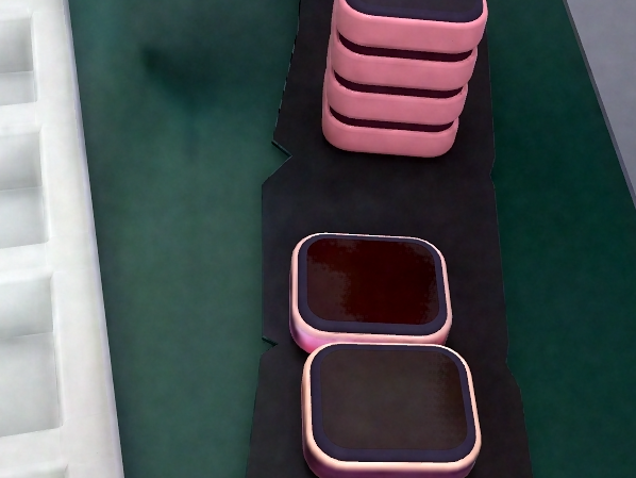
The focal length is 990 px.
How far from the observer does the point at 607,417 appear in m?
0.308

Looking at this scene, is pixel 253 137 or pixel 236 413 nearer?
pixel 236 413

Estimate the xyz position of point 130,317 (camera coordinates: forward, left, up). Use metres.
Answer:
(0.317, 0.060, -0.025)

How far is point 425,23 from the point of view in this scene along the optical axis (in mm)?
322

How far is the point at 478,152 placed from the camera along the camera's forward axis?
376mm

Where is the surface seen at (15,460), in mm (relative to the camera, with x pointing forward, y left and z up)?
(247, 76, -55)

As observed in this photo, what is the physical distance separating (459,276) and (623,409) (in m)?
0.068

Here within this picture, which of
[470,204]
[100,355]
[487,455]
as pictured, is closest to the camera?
[100,355]

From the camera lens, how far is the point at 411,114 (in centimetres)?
35.2

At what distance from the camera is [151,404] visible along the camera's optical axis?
0.974 feet

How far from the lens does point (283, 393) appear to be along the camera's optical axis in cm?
30.0

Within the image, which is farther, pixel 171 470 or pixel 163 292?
pixel 163 292

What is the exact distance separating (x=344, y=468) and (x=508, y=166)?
15.4 centimetres

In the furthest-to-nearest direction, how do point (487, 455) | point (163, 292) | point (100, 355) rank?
point (163, 292)
point (487, 455)
point (100, 355)

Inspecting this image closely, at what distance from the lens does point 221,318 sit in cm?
31.9

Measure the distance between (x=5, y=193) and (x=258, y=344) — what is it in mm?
104

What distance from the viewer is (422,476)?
0.903 ft

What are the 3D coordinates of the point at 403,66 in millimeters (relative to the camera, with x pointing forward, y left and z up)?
(335, -29, 58)

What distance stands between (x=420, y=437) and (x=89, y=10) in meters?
0.241

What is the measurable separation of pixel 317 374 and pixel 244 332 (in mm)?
39

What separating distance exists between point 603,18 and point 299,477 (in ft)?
5.226

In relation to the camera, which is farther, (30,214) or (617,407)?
(30,214)

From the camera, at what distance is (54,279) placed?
0.935 feet
